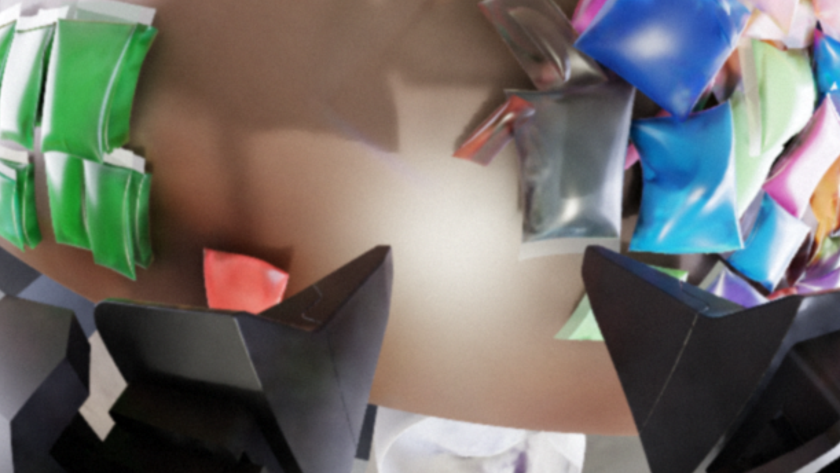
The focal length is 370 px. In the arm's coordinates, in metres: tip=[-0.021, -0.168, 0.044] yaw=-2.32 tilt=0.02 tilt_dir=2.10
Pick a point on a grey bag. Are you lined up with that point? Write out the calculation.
Grey bag: pixel (595, 118)
Where the gripper would land: (476, 201)
Gap right in the picture ≈ 0.042 m
Gap up in the picture ≈ 0.040 m
Picture right, in the arm's axes = (cos(yaw), sin(yaw)) = (cos(-2.32), sin(-2.32)) = (-0.681, -0.732)
Picture up, in the arm's axes = (-sin(yaw), cos(yaw)) = (0.732, -0.681)
Move = gap right × picture right + gap up × picture up = 0.042 × (-0.681, -0.732) + 0.040 × (0.732, -0.681) = (0.001, -0.058) m
Goal = tip + move = (-0.021, -0.168) + (0.001, -0.058) = (-0.020, -0.226) m
Distance to move = √(0.001² + (-0.058)²) = 0.058 m
Lined up (within 0.02 m)? 0.058 ≥ 0.02, so no
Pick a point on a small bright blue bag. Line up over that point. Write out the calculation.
Small bright blue bag: pixel (675, 186)
Where the gripper would land: (476, 201)
Gap right in the picture ≈ 0.076 m
Gap up in the picture ≈ 0.019 m
Picture right, in the arm's axes = (cos(yaw), sin(yaw)) = (cos(-2.32), sin(-2.32)) = (-0.681, -0.732)
Picture up, in the arm's axes = (-sin(yaw), cos(yaw)) = (0.732, -0.681)
Move = gap right × picture right + gap up × picture up = 0.076 × (-0.681, -0.732) + 0.019 × (0.732, -0.681) = (-0.038, -0.069) m
Goal = tip + move = (-0.021, -0.168) + (-0.038, -0.069) = (-0.059, -0.237) m
Distance to move = √((-0.038)² + (-0.069)²) = 0.079 m
Lined up before moving (within 0.02 m)? 0.079 ≥ 0.02, so no
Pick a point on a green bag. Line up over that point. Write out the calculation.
Green bag: pixel (88, 58)
Where the gripper would land: (476, 201)
Gap right in the picture ≈ -0.167 m
Gap up in the picture ≈ 0.085 m
Picture right, in the arm's axes = (cos(yaw), sin(yaw)) = (cos(-2.32), sin(-2.32)) = (-0.681, -0.732)
Picture up, in the arm's axes = (-sin(yaw), cos(yaw)) = (0.732, -0.681)
Move = gap right × picture right + gap up × picture up = -0.167 × (-0.681, -0.732) + 0.085 × (0.732, -0.681) = (0.176, 0.064) m
Goal = tip + move = (-0.021, -0.168) + (0.176, 0.064) = (0.155, -0.104) m
Distance to move = √(0.176² + 0.064²) = 0.187 m
Lined up before moving (within 0.02 m)? 0.187 ≥ 0.02, so no
